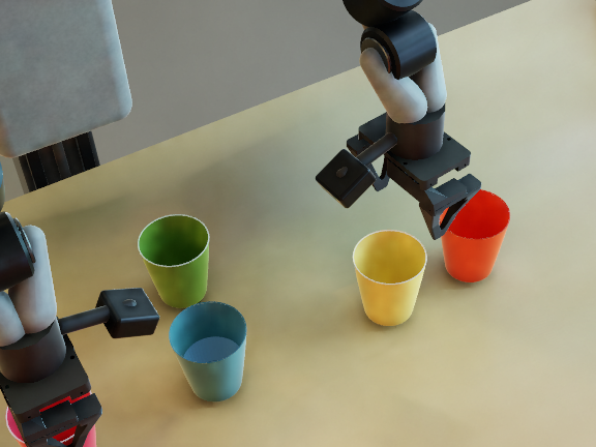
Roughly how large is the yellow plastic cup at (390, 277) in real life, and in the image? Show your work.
Actual span ≈ 10.5 cm
Edges: (390, 229), (390, 325)
Span in pixels = 325 − 229 = 96 px
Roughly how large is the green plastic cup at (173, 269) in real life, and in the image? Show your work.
Actual span ≈ 10.4 cm
Edges: (173, 214), (173, 307)
Span in pixels = 307 − 214 = 93 px
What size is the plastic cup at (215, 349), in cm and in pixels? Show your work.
Actual span ≈ 10.0 cm
Edges: (193, 304), (236, 391)
Span in pixels = √((236 − 193)² + (391 − 304)²) = 97 px
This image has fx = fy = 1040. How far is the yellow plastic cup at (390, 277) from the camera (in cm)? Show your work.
Distance from the camera = focal length × actual span / span in pixels = 1040 × 10.5 / 96 = 113.8 cm
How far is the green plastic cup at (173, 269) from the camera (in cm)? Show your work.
Distance from the camera = focal length × actual span / span in pixels = 1040 × 10.4 / 93 = 116.3 cm
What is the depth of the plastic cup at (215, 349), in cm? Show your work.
Distance from the camera = focal length × actual span / span in pixels = 1040 × 10.0 / 97 = 107.2 cm
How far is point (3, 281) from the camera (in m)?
0.802
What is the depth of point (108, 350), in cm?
112.9
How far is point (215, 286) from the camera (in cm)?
118.6
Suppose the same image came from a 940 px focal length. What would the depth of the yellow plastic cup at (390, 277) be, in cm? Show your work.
Distance from the camera = focal length × actual span / span in pixels = 940 × 10.5 / 96 = 102.8 cm
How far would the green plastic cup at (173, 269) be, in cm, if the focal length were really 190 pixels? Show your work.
Distance from the camera = focal length × actual span / span in pixels = 190 × 10.4 / 93 = 21.2 cm
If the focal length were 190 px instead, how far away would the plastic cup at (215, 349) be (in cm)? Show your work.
Distance from the camera = focal length × actual span / span in pixels = 190 × 10.0 / 97 = 19.6 cm
